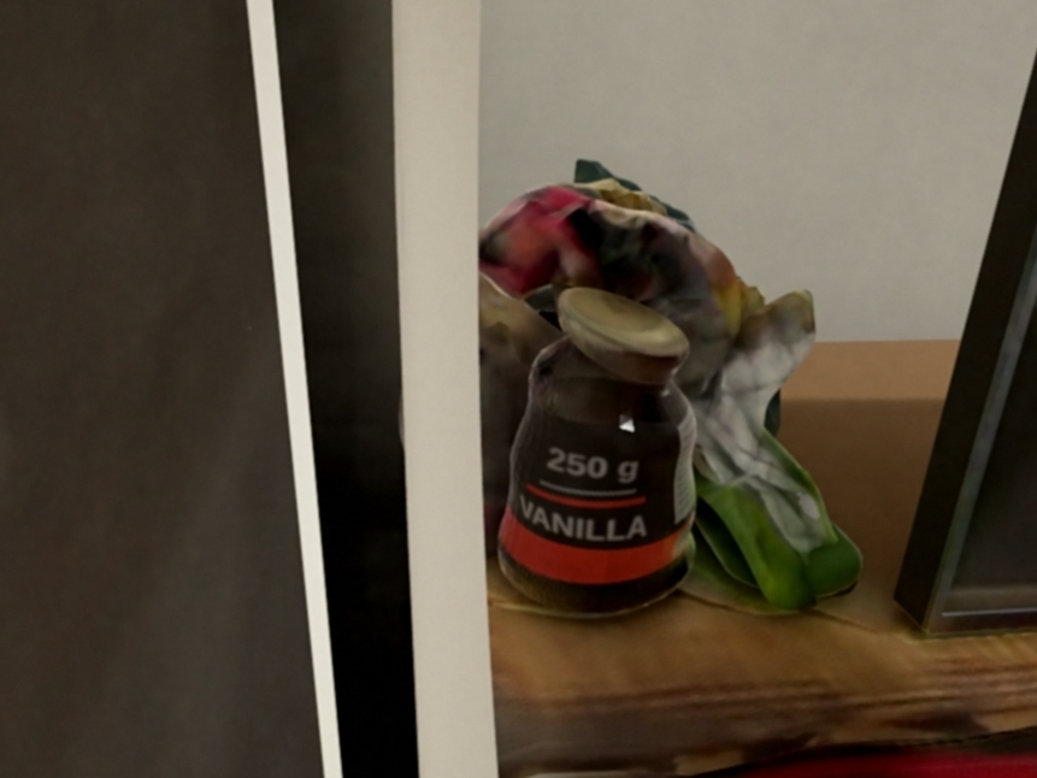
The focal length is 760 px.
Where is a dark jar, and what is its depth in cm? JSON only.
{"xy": [618, 452], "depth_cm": 31.4}
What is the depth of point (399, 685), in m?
0.856
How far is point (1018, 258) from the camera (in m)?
0.295
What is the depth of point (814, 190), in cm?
68.3
